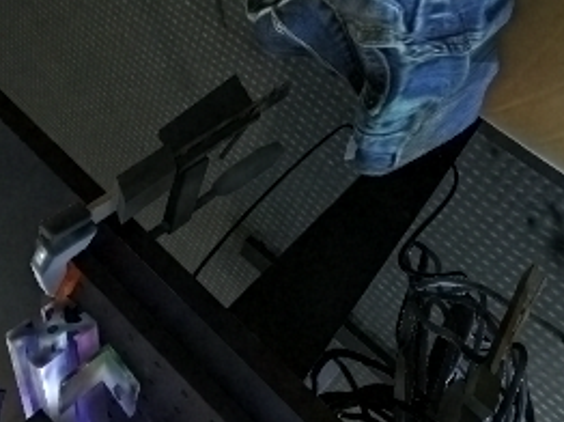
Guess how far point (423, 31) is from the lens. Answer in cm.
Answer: 29.5 cm
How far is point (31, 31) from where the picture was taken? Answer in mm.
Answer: 1687 mm
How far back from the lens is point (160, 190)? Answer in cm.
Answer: 34.6 cm
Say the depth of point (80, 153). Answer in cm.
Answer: 189.3 cm
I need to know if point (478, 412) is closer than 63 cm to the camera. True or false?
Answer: true
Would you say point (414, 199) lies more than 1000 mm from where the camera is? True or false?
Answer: false
